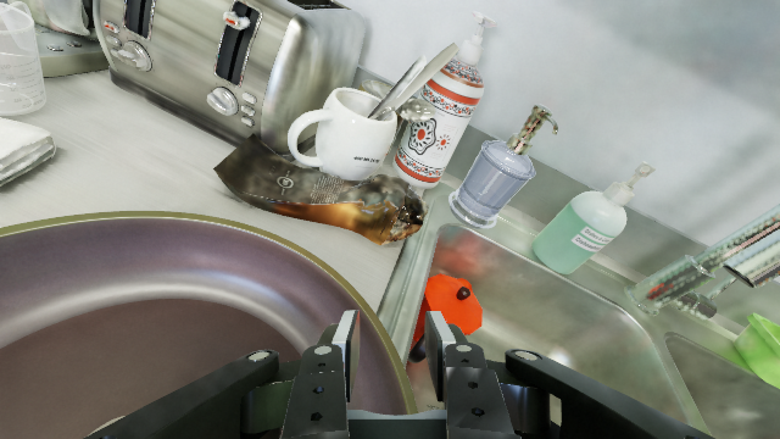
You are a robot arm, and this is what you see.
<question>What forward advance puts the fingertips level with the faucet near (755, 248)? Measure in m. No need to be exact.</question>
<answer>About 0.14 m along the axis.</answer>
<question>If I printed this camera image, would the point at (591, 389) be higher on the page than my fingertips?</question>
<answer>No.</answer>
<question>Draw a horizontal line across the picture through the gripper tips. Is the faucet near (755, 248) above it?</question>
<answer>Yes.</answer>
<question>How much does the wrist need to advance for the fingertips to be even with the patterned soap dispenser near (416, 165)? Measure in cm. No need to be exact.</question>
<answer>About 36 cm, forward only.</answer>
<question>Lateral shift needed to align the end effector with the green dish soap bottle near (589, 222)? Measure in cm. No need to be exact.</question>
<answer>Best guess: 28 cm to the right.</answer>
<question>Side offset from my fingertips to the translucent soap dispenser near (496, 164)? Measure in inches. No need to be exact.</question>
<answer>Something like 6 in to the right.</answer>
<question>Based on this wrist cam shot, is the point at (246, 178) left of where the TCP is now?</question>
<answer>Yes</answer>
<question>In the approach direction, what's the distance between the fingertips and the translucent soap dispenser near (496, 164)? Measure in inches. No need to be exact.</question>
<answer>Around 11 in forward.</answer>
